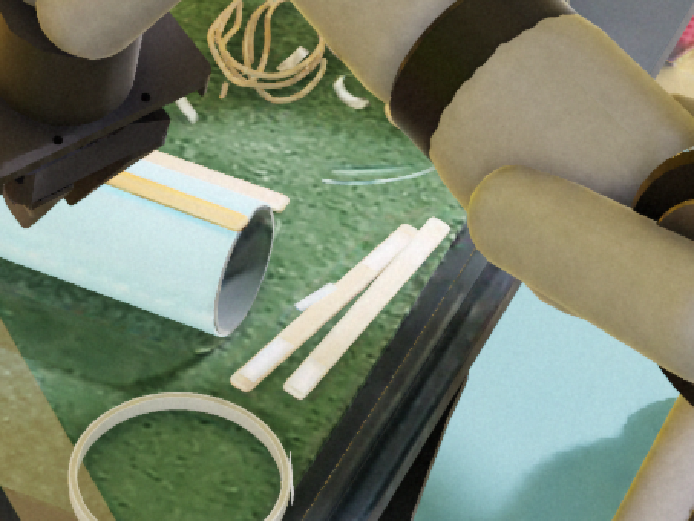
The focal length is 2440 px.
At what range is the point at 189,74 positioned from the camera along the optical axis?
944mm

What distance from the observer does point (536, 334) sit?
1428 mm

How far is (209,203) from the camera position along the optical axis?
42.66 inches

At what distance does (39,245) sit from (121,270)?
0.138 feet

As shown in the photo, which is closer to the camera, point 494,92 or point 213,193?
point 494,92

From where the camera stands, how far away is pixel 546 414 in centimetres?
138.4

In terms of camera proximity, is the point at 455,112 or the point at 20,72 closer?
the point at 455,112

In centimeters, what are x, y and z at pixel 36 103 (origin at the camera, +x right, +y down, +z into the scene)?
(-11.6, -5.9, 91.1)

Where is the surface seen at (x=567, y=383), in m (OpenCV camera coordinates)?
(0.126, 0.071, 1.401)

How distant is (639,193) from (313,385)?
1.417ft

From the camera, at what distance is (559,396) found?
1394 mm

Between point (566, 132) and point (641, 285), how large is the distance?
0.226 feet

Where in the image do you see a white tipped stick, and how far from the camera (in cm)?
(343, 336), 111.7 cm

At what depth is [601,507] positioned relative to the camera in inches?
52.49

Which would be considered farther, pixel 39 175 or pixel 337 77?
pixel 337 77

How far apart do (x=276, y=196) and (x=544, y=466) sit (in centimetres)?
26.8

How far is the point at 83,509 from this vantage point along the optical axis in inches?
40.48

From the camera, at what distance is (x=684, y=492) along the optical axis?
1.10 meters
